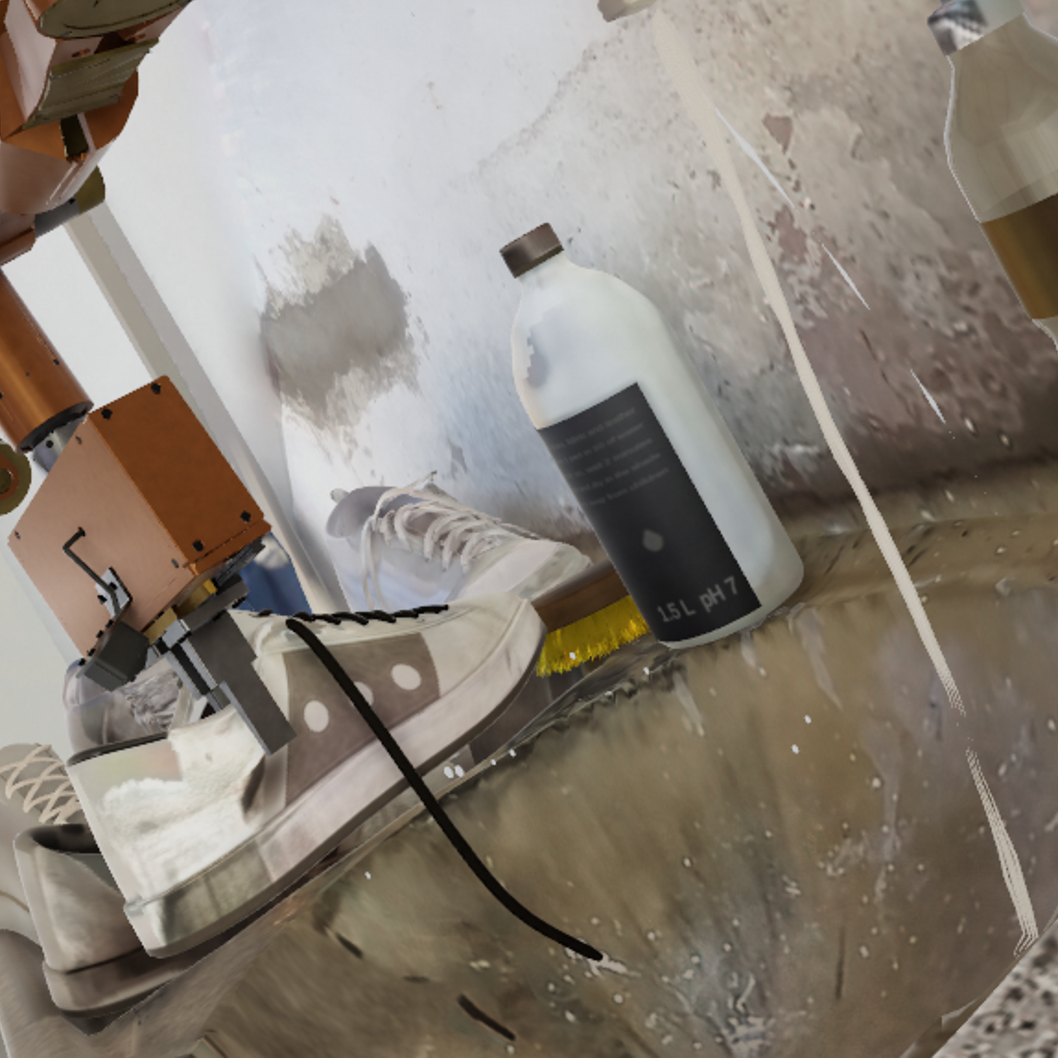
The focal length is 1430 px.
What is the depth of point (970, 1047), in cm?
33.2
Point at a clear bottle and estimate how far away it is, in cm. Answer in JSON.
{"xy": [1057, 225], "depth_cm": 44.6}
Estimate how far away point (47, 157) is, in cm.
49.6
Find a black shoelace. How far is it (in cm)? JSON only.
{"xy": [321, 657], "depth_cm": 67.9}
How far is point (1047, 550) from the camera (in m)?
0.638
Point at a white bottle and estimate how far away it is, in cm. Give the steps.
Position in the image: (603, 395)
Endpoints: (536, 258), (743, 628)
Size in the image = sqrt((743 - 536)**2 + (628 - 258)**2) = 424 px
Real size ~ 23.0 cm
Depth = focal length * real size / size in the image = 1430 * 23.0 / 424 = 77.6 cm
